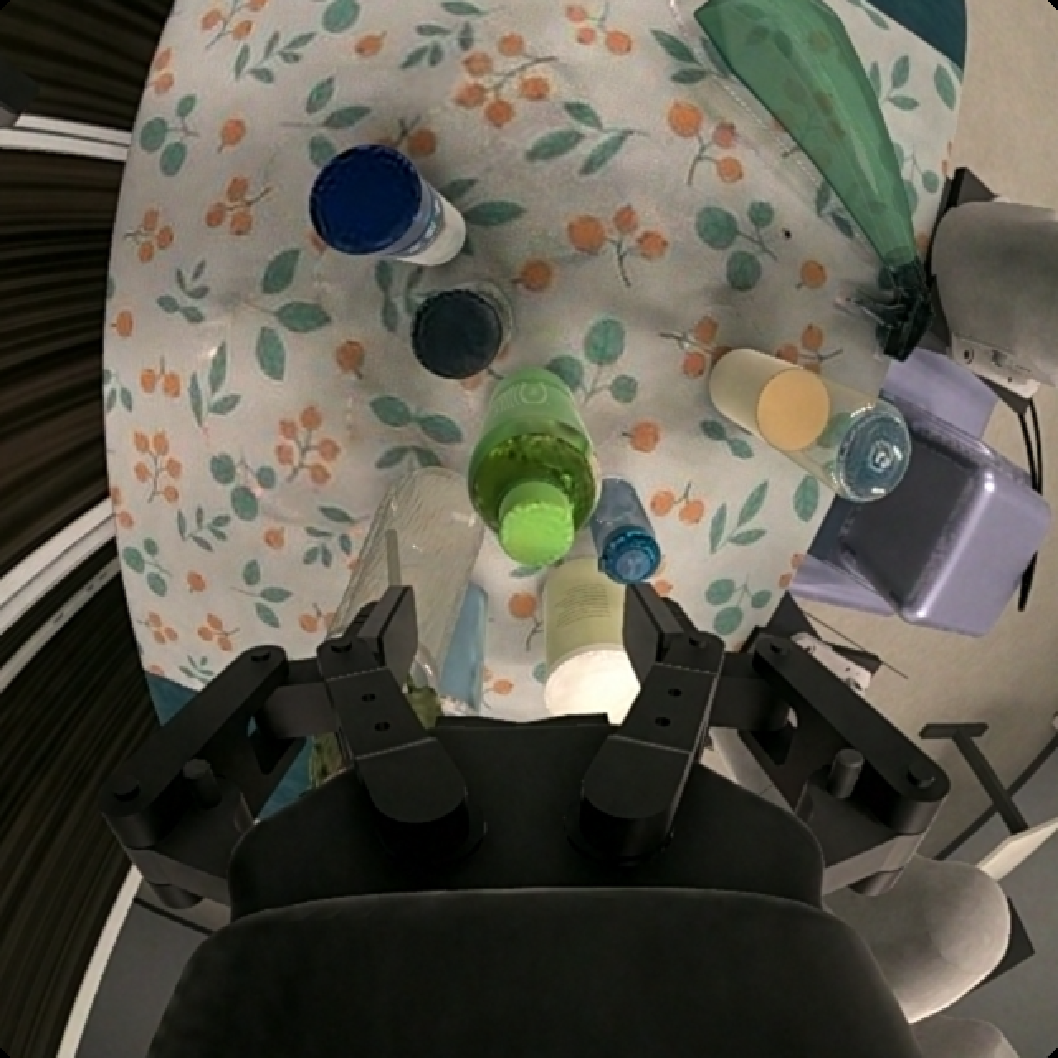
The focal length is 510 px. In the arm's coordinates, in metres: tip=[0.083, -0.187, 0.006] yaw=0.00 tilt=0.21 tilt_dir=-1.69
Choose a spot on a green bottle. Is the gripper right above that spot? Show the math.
Green bottle: pixel (526, 448)
Going straight down, the gripper lands at: (521, 544)
Offset right in the picture: about 0.001 m
Offset up in the picture: about 0.026 m
Picture right, in the arm's axes = (cos(yaw), sin(yaw)) = (cos(0.00), sin(0.00)) = (1.000, 0.000)
Picture up, in the arm's axes = (-sin(yaw), cos(yaw)) = (0.000, 1.000)
Move = offset right * picture right + offset up * picture up = 0.001 * (1.000, 0.000) + 0.026 * (0.000, 1.000) = (0.001, 0.026) m
Goal = tip + move = (0.083, -0.187) + (0.001, 0.026) = (0.084, -0.161) m
Distance to move = sqrt(0.001^2 + 0.026^2) = 0.026 m
Lined up (within 0.02 m)? 0.026 >= 0.02, so no
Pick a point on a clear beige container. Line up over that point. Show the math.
Clear beige container: pixel (817, 424)
Going straight down, the gripper lands at: (521, 544)
Offset right in the picture: about 0.147 m
Offset up in the picture: about 0.036 m
Picture right, in the arm's axes = (cos(yaw), sin(yaw)) = (cos(0.00), sin(0.00)) = (1.000, 0.000)
Picture up, in the arm's axes = (-sin(yaw), cos(yaw)) = (0.000, 1.000)
Move = offset right * picture right + offset up * picture up = 0.147 * (1.000, 0.000) + 0.036 * (0.000, 1.000) = (0.147, 0.036) m
Goal = tip + move = (0.083, -0.187) + (0.147, 0.036) = (0.230, -0.151) m
Distance to move = sqrt(0.147^2 + 0.036^2) = 0.151 m
Lined up already (within 0.02 m)? 0.151 >= 0.02, so no
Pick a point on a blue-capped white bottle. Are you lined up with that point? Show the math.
Blue-capped white bottle: pixel (452, 228)
Going straight down, the gripper lands at: (521, 544)
Offset right in the picture: about -0.042 m
Offset up in the picture: about 0.130 m
Picture right, in the arm's axes = (cos(yaw), sin(yaw)) = (cos(0.00), sin(0.00)) = (1.000, 0.000)
Picture up, in the arm's axes = (-sin(yaw), cos(yaw)) = (0.000, 1.000)
Move = offset right * picture right + offset up * picture up = -0.042 * (1.000, 0.000) + 0.130 * (0.000, 1.000) = (-0.042, 0.130) m
Goal = tip + move = (0.083, -0.187) + (-0.042, 0.130) = (0.041, -0.057) m
Distance to move = sqrt((-0.042)^2 + 0.130^2) = 0.137 m
Lined up (within 0.02 m)? 0.137 >= 0.02, so no
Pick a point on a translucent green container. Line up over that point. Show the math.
Translucent green container: pixel (812, 60)
Going straight down, the gripper lands at: (521, 544)
Offset right in the picture: about 0.178 m
Offset up in the picture: about 0.265 m
Picture right, in the arm's axes = (cos(yaw), sin(yaw)) = (cos(0.00), sin(0.00)) = (1.000, 0.000)
Picture up, in the arm's axes = (-sin(yaw), cos(yaw)) = (0.000, 1.000)
Move = offset right * picture right + offset up * picture up = 0.178 * (1.000, 0.000) + 0.265 * (0.000, 1.000) = (0.178, 0.265) m
Goal = tip + move = (0.083, -0.187) + (0.178, 0.265) = (0.261, 0.078) m
Distance to move = sqrt(0.178^2 + 0.265^2) = 0.319 m
Lined up already (within 0.02 m)? 0.319 >= 0.02, so no
